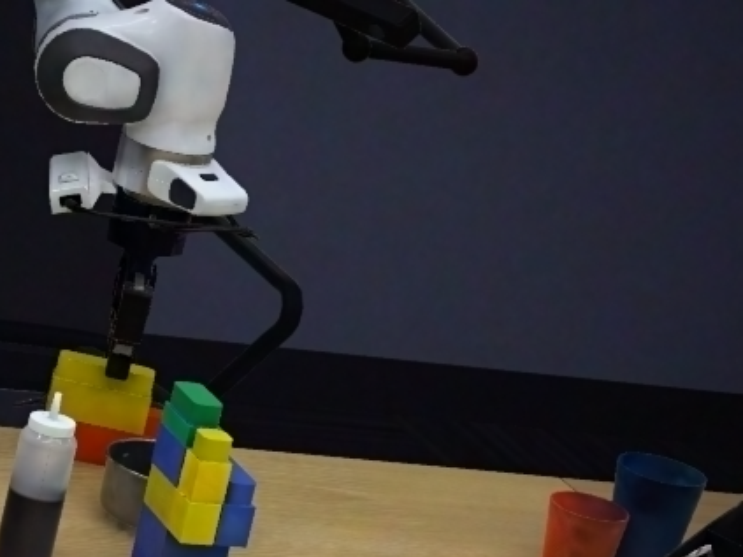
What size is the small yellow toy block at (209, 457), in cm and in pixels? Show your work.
Real size ≈ 6.4 cm
Endpoints: (199, 502), (216, 429)
Size in pixels = sqrt((216 - 199)^2 + (502 - 429)^2) = 75 px
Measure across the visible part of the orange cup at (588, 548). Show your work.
Real size ≈ 6.6 cm
Endpoints: (544, 537), (614, 555)
Size in pixels = sqrt((614 - 544)^2 + (555 - 537)^2) = 72 px
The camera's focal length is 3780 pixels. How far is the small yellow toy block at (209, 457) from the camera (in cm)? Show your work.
Depth = focal length * real size / size in pixels = 3780 * 6.4 / 75 = 322.6 cm
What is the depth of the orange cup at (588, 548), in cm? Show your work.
Depth = focal length * real size / size in pixels = 3780 * 6.6 / 72 = 346.5 cm
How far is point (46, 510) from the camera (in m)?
3.180
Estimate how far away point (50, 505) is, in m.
3.180
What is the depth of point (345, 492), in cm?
367.0
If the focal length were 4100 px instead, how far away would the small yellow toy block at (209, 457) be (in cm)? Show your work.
Depth = focal length * real size / size in pixels = 4100 * 6.4 / 75 = 349.9 cm
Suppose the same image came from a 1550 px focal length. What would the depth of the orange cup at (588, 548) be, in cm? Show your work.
Depth = focal length * real size / size in pixels = 1550 * 6.6 / 72 = 142.1 cm
